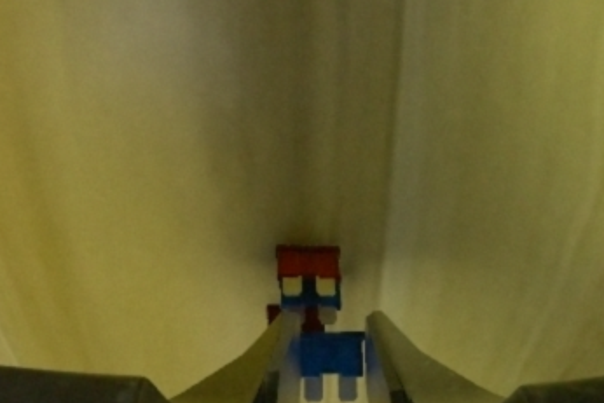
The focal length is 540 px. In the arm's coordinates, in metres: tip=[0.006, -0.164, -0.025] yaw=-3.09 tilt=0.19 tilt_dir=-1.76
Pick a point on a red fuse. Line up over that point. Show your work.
Red fuse: at (315, 257)
Spot straight below the gripper: (327, 275)
Gap right in the picture ≈ -0.003 m
Gap up in the picture ≈ 0.000 m
Picture right, in the arm's axes = (cos(yaw), sin(yaw)) = (cos(-3.09), sin(-3.09)) = (-0.999, -0.052)
Picture up, in the arm's axes = (-sin(yaw), cos(yaw)) = (0.052, -0.999)
Move = gap right * picture right + gap up * picture up = -0.003 * (-0.999, -0.052) + 0.000 * (0.052, -0.999) = (0.003, 0.000) m
New position = tip + move = (0.006, -0.164) + (0.003, 0.000) = (0.009, -0.164) m
Distance to move = sqrt(0.003^2 + 0.000^2) = 0.003 m
Already lined up (within 0.02 m)? 0.003 < 0.02, so yes
